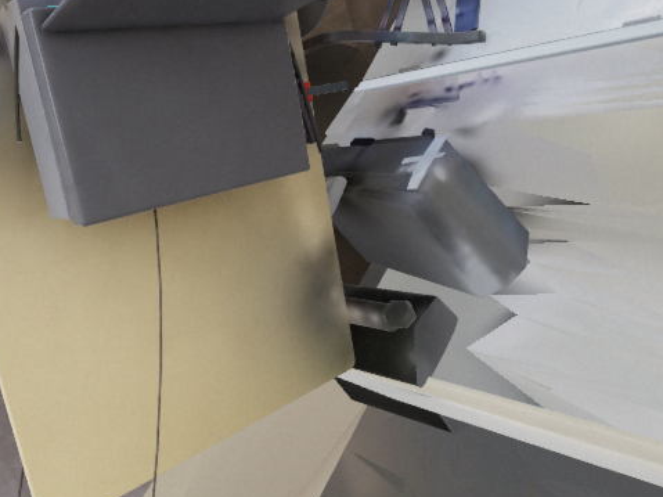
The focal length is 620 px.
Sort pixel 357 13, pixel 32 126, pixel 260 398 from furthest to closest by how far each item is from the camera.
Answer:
pixel 357 13 → pixel 260 398 → pixel 32 126

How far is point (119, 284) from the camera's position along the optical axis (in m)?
1.00

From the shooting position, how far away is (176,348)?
1079mm

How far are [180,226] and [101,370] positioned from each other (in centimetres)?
27.1

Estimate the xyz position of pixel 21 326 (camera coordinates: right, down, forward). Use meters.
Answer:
(-0.458, 0.115, 0.901)

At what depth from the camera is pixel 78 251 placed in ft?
3.12

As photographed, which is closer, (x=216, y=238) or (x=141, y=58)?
(x=141, y=58)

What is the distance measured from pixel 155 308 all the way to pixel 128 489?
0.30 meters

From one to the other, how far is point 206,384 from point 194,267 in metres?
0.21

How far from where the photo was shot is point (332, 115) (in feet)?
7.70

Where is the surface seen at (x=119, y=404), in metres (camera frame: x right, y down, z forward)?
(-0.349, 0.257, 1.013)

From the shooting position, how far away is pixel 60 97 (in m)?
0.79

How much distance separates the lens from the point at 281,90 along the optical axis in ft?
3.40

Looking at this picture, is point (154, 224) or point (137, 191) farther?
point (154, 224)

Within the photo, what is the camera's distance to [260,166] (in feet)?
3.34

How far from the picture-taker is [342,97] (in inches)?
93.50

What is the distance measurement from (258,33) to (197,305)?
476 millimetres
